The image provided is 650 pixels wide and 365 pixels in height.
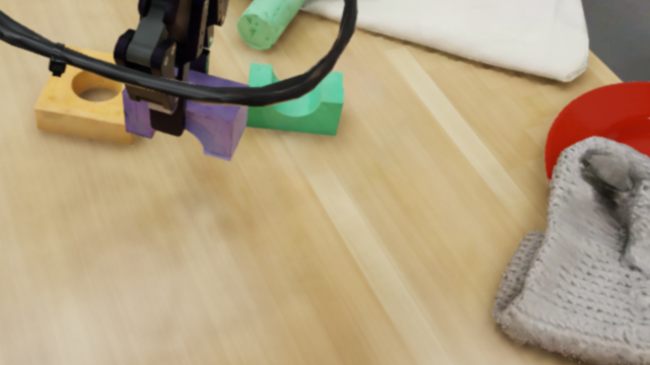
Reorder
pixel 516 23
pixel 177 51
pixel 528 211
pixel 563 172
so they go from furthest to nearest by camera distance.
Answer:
pixel 516 23
pixel 528 211
pixel 563 172
pixel 177 51

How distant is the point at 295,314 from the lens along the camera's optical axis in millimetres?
486

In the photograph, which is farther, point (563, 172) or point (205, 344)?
point (563, 172)

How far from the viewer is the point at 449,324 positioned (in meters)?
0.500

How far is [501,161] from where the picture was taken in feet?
1.986

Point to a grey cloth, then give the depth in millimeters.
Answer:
[623, 301], 490 millimeters

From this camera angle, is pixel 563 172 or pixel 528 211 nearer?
pixel 563 172

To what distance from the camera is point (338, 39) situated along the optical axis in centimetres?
35.9

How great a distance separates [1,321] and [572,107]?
461 millimetres

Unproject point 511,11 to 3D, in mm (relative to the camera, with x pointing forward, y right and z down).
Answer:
(727, 180, -165)

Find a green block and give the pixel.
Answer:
(262, 13)

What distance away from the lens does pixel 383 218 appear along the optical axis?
1.802ft

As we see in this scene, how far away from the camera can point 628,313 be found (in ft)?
1.585

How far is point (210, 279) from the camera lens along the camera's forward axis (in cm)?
49.3

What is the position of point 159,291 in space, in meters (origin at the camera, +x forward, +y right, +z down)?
(0.481, -0.108, 0.071)

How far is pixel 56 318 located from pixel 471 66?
16.46 inches

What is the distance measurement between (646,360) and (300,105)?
297mm

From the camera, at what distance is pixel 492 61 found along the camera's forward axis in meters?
0.673

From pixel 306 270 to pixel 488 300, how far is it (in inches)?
4.95
